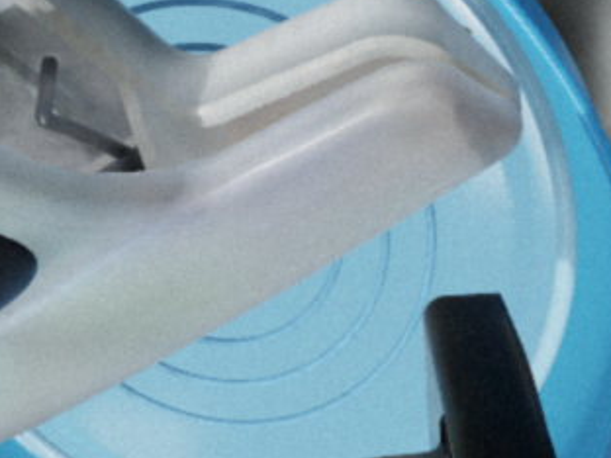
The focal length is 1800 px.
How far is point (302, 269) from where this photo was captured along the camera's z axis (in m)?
0.200

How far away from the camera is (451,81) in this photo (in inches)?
7.08

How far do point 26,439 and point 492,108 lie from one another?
0.283ft

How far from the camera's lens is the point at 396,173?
0.186 metres

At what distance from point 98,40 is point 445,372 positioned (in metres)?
0.056

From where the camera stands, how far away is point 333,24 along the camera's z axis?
0.602 feet

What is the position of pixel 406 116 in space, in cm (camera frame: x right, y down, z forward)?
(1.0, -1.1, 17.8)

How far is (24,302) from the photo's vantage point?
17.8 centimetres

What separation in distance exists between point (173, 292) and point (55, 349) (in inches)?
0.63

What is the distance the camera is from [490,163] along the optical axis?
191 millimetres

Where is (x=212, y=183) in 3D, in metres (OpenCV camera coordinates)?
(-0.009, -0.005, 0.182)

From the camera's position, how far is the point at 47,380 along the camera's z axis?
209mm

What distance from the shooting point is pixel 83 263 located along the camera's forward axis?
0.578ft

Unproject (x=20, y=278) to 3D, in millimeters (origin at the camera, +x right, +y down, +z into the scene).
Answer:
(-27, 5, 169)

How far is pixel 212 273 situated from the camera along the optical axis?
19.5 cm
